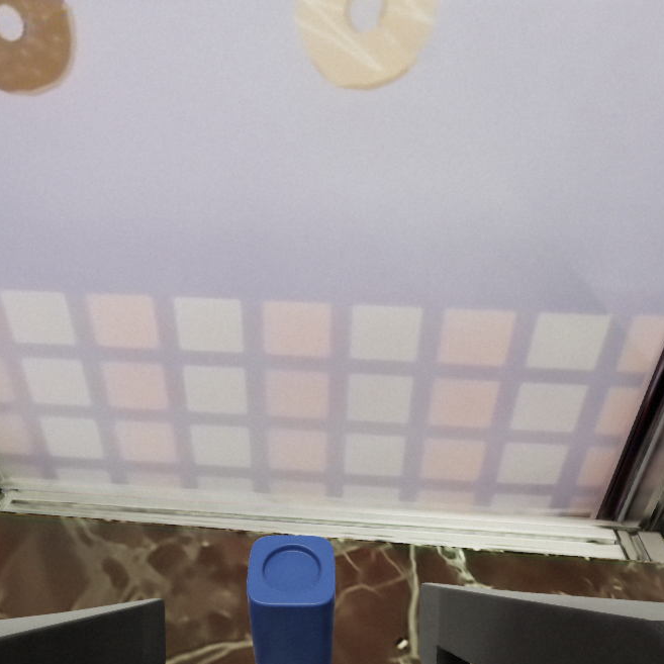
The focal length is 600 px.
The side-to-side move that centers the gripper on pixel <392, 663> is 6.7 centimetres to the right.
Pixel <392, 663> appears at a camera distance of 43.8 centimetres.
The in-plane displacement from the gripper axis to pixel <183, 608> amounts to 9.3 centimetres to the left and 16.2 centimetres down.
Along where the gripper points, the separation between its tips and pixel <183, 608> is 34.5 centimetres.
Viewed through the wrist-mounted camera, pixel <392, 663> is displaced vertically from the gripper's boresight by 18.4 centimetres down.
